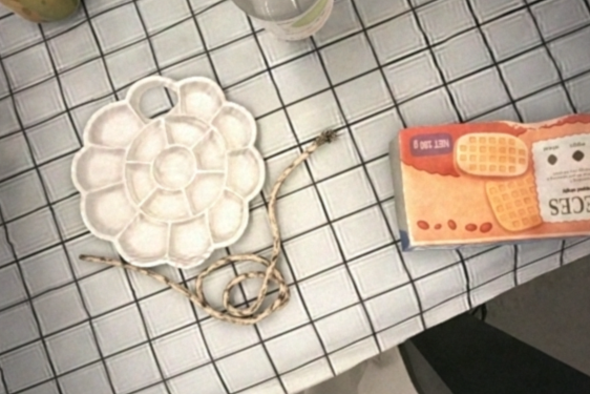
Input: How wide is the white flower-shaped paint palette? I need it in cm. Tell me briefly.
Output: Around 18.0 centimeters, I'd say.
